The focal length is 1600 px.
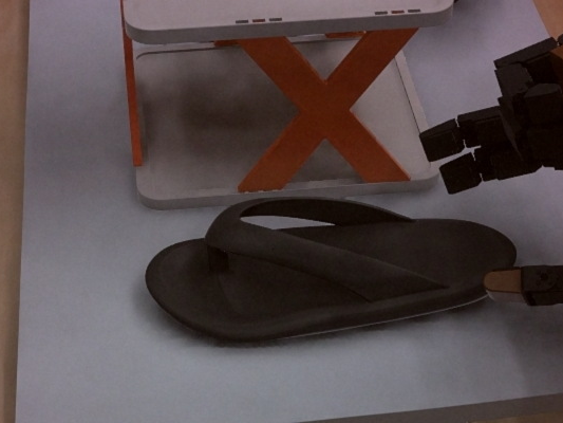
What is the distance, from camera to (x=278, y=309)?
1.204 metres

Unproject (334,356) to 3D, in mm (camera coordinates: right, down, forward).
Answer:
(39, 108, 1187)

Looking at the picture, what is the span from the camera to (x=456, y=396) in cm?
115.4

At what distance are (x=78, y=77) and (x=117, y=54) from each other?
0.053m

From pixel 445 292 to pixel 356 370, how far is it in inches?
3.74

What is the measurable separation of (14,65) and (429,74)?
1.312 ft

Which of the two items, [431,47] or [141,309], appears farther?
[431,47]

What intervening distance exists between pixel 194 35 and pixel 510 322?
0.327m

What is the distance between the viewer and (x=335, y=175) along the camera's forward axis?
4.430ft

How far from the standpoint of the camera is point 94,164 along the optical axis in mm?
1380

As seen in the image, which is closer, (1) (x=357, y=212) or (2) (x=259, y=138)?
(1) (x=357, y=212)

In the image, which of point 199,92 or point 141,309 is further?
point 199,92

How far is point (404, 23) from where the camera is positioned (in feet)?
4.085

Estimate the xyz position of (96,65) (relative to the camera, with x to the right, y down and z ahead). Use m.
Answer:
(-0.175, -0.138, 1.507)

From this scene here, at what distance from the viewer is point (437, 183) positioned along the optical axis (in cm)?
135.6

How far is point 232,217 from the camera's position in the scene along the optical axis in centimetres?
122.4

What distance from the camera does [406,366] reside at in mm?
1179
